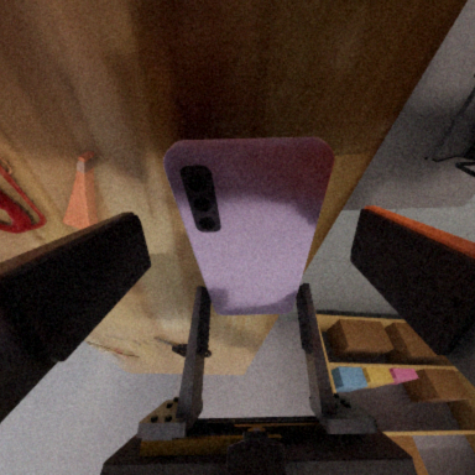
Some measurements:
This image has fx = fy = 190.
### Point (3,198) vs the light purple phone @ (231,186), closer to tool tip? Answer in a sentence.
That would be the light purple phone.

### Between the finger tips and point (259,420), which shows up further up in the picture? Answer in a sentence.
In the picture, the finger tips appear further up.

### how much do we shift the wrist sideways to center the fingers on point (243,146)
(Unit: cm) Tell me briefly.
Around 0.2 cm left.

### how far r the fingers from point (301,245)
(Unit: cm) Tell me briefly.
4.2 cm in a straight line.

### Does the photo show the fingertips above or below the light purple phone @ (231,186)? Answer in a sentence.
In the photo, the fingertips are below the light purple phone @ (231,186).

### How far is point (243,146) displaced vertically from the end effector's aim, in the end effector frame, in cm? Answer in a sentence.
Move 3.5 cm up.

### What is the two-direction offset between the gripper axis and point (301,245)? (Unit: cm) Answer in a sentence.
It's 3.0 cm right and 1.6 cm down in the gripper's frame.

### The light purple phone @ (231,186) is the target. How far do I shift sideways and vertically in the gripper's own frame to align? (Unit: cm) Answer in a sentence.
Move 0.8 cm left and 2.0 cm up.

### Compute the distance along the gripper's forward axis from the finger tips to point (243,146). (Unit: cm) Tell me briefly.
Close to 0.7 cm.

